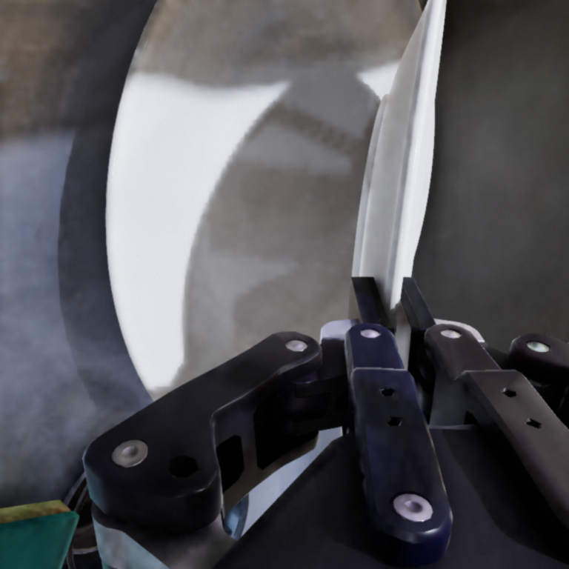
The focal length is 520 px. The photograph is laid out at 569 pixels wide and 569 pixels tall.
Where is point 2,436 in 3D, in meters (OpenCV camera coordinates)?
(-0.103, 0.055, 0.191)

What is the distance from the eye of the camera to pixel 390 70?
0.310m

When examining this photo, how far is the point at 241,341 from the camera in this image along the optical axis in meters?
0.264

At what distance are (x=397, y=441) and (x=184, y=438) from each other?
0.036 metres

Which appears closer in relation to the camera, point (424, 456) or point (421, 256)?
point (424, 456)

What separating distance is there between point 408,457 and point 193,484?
0.033 metres

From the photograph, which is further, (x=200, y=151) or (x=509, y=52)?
(x=509, y=52)

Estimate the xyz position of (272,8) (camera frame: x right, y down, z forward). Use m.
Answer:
(-0.005, -0.117, 0.222)

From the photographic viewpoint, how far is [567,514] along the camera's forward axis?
71mm

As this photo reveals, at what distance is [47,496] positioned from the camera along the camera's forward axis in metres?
0.214

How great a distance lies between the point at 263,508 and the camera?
0.356 metres

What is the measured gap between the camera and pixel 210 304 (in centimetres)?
23.9

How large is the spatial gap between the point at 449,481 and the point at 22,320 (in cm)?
15.7

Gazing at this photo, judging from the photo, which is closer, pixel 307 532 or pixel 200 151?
pixel 307 532

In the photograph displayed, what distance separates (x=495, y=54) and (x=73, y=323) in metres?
0.301

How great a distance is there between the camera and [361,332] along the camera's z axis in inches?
4.97

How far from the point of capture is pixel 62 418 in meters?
0.211
